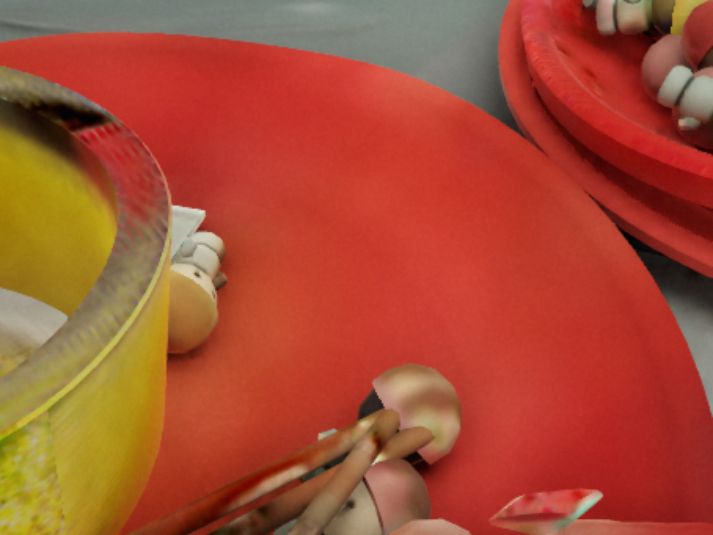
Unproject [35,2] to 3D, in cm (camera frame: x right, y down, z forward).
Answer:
(-10.8, -8.9, 33.7)

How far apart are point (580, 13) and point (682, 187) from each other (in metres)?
0.084

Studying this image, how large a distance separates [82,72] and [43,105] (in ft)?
0.388

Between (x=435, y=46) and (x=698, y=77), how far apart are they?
93 millimetres

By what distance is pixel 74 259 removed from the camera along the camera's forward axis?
186 mm

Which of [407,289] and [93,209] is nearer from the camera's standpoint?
[93,209]

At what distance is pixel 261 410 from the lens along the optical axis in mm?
209

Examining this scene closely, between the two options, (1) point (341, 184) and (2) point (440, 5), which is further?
(2) point (440, 5)

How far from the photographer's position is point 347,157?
0.253 meters

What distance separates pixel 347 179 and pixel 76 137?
99 mm

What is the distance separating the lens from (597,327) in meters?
0.203

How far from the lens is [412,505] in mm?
176

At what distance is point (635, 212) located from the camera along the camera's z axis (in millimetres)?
221

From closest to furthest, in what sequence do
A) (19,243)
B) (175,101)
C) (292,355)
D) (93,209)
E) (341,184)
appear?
(93,209) → (19,243) → (292,355) → (341,184) → (175,101)

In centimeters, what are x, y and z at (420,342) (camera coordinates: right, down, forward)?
(1.3, 1.6, 21.9)

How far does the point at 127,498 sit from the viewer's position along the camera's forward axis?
0.166 m

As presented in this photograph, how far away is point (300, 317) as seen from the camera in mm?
226

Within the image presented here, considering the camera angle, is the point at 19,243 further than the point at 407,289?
No

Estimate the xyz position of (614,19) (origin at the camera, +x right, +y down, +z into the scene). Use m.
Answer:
(0.065, -0.063, 0.260)

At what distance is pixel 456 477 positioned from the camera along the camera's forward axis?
0.195 m

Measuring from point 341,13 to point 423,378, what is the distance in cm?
16.4

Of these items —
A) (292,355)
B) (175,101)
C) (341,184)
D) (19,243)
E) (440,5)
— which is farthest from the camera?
(440,5)

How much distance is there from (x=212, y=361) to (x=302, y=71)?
8.7cm
